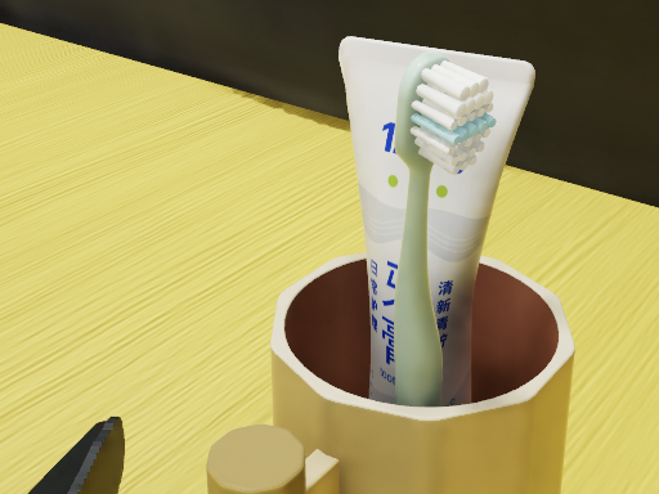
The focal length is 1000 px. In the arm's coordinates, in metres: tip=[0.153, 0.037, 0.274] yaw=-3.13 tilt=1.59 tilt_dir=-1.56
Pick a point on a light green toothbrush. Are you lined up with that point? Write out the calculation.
Light green toothbrush: pixel (440, 102)
Where the gripper would land if lowered vertically: below the picture
Offset right in the picture ≈ -0.001 m
Offset up in the picture ≈ 0.078 m
Picture right, in the arm's axes = (cos(yaw), sin(yaw)) = (cos(-3.13), sin(-3.13)) = (-1.000, -0.012)
Picture up, in the arm's axes = (-sin(yaw), cos(yaw)) = (0.012, -1.000)
Move = offset right × picture right + offset up × picture up = -0.001 × (-1.000, -0.012) + 0.078 × (0.012, -1.000) = (0.002, -0.078) m
Target = tip + move = (0.153, 0.037) + (0.002, -0.078) = (0.155, -0.041) m
Distance to move = √(0.002² + (-0.078)²) = 0.078 m
Lined up (within 0.02 m)? 0.078 ≥ 0.02, so no
